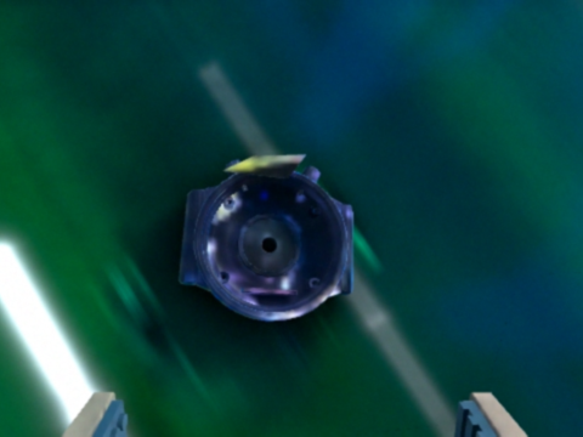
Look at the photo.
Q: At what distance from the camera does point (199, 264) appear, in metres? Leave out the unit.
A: 0.119
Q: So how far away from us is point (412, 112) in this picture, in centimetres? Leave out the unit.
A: 15.8
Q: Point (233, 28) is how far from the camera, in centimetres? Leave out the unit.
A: 15.1
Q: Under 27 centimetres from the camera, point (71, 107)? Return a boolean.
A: True
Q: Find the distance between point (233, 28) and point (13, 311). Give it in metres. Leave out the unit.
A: 0.110
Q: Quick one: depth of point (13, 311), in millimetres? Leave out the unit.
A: 116
